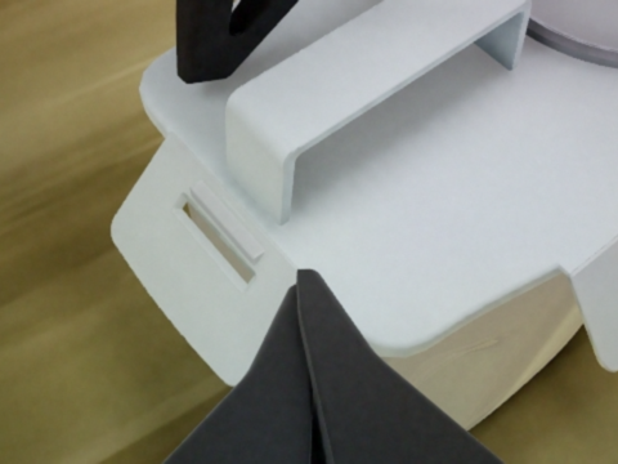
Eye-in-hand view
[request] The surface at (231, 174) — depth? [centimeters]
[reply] 18.1 centimeters
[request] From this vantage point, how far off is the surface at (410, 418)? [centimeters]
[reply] 7.8 centimeters
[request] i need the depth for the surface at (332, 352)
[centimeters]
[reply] 9.3 centimeters
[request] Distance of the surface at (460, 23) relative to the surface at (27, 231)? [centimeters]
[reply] 24.4 centimeters
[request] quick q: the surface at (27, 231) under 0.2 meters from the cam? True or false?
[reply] false
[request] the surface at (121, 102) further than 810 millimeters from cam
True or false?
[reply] false
